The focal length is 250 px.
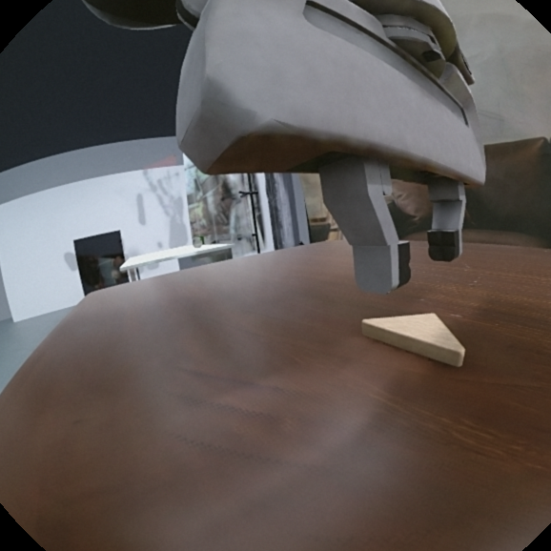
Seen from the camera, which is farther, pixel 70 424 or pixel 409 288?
pixel 409 288

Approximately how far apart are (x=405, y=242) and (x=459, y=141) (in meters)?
0.081

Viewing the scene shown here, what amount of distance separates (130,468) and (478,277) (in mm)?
296

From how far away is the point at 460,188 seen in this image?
0.368 feet

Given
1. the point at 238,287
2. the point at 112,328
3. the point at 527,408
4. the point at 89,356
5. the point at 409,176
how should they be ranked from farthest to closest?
1. the point at 238,287
2. the point at 112,328
3. the point at 89,356
4. the point at 409,176
5. the point at 527,408

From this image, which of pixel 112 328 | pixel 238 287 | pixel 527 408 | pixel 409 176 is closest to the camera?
pixel 527 408

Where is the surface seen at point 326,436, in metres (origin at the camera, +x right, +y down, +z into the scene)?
(0.016, 0.053, 0.069)

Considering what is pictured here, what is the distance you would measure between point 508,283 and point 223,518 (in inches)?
10.46

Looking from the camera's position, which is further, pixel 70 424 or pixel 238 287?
pixel 238 287

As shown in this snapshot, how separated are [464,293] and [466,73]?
168mm

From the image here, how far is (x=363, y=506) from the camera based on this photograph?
4.0cm

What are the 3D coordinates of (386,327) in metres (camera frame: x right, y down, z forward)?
(0.058, 0.027, 0.120)

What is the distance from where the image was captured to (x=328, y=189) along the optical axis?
0.268ft

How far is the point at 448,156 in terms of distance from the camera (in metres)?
0.085

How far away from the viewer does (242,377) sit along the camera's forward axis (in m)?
0.112

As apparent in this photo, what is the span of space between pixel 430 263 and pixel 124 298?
431 millimetres

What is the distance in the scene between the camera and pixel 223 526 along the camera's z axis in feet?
0.128

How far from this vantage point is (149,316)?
22.3 centimetres

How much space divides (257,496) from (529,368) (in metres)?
0.120

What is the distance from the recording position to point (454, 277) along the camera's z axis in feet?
0.683

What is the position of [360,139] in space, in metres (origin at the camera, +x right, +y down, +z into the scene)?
(0.022, -0.035, 0.055)

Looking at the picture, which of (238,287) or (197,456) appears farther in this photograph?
(238,287)

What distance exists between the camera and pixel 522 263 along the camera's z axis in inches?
8.20
